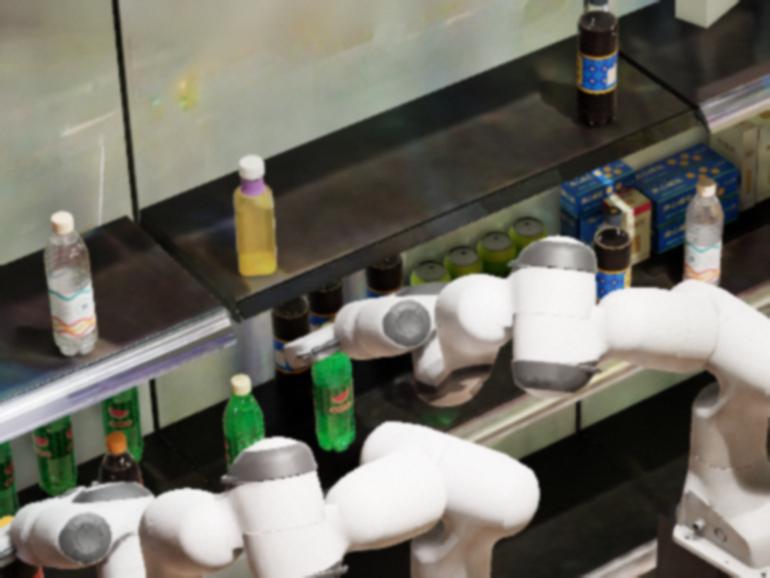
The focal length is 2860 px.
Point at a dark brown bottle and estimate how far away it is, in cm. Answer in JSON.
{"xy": [591, 74], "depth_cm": 445.0}
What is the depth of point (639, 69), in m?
4.669
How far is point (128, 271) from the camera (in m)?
4.254
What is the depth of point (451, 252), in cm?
481.7
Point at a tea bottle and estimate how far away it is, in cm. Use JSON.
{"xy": [253, 208], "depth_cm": 415.6}
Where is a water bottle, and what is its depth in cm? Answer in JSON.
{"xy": [66, 301], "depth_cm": 402.4}
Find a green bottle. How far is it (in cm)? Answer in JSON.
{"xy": [339, 422], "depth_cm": 448.8}
